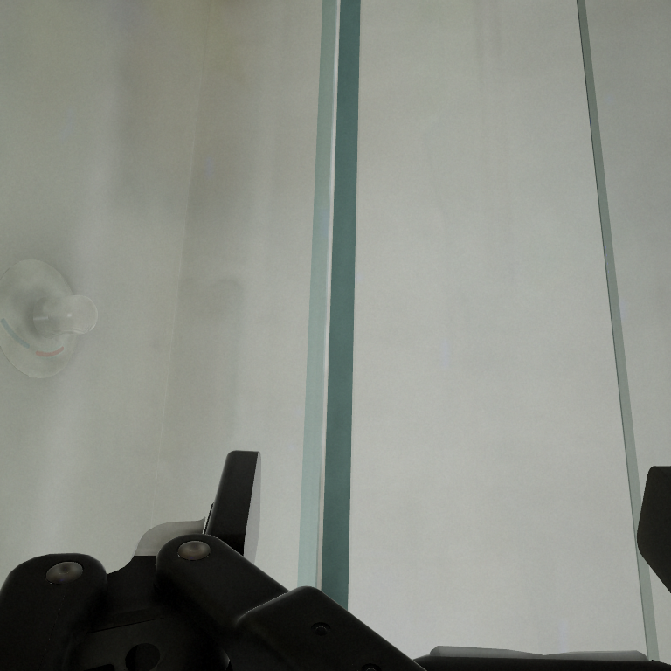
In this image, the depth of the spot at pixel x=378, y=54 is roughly 147.3 cm.
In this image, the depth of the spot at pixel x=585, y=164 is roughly 124.2 cm.
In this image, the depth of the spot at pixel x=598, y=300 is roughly 115.7 cm.
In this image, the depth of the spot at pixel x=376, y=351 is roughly 125.8 cm.
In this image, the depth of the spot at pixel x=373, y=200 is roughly 136.2 cm.
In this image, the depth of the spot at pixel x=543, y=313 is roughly 118.1 cm.
